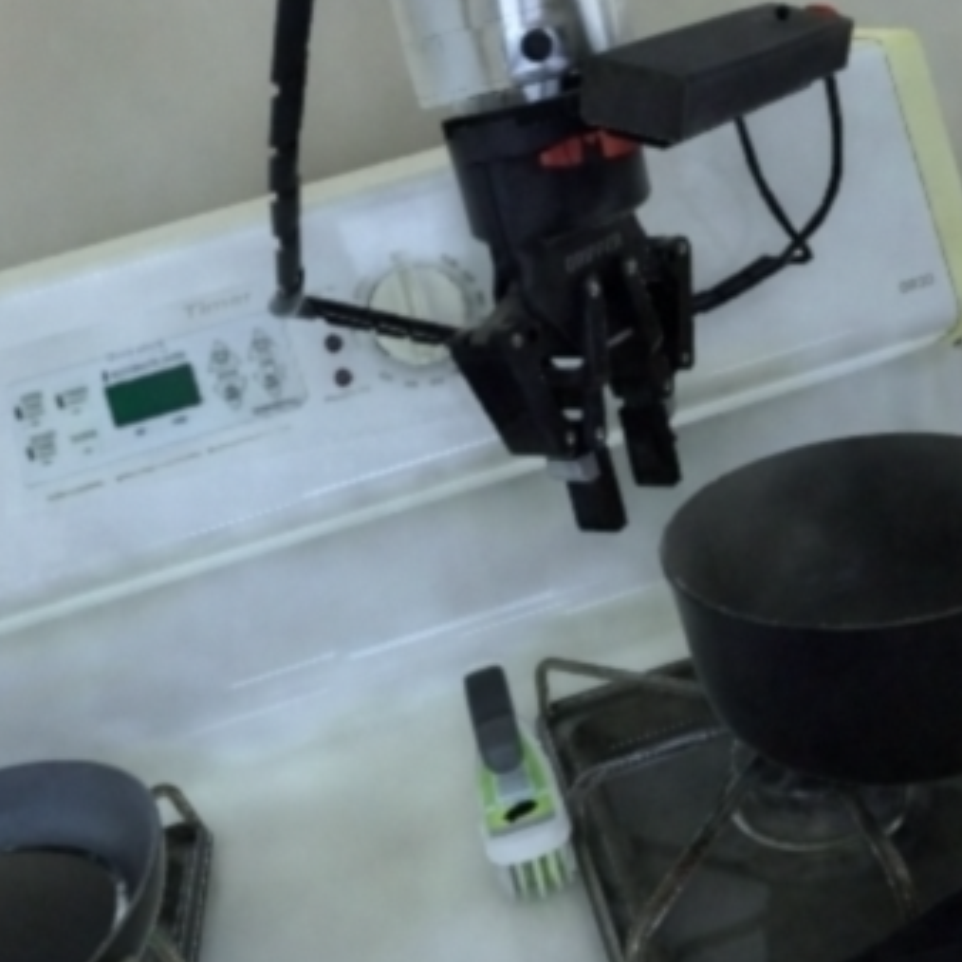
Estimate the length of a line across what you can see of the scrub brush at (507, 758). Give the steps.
Real span ≈ 10.6 cm
Edge pixels: (483, 660), (542, 895)
Apparent span = √((542 − 483)² + (895 − 660)²) = 242 px
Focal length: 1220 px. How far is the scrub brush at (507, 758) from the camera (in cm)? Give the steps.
Depth = focal length × real span / apparent span = 1220 × 10.6 / 242 = 53.4 cm
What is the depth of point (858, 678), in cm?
43.8
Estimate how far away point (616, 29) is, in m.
0.44
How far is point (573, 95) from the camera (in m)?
0.43
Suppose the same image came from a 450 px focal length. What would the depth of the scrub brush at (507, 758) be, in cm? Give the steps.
Depth = focal length × real span / apparent span = 450 × 10.6 / 242 = 19.7 cm
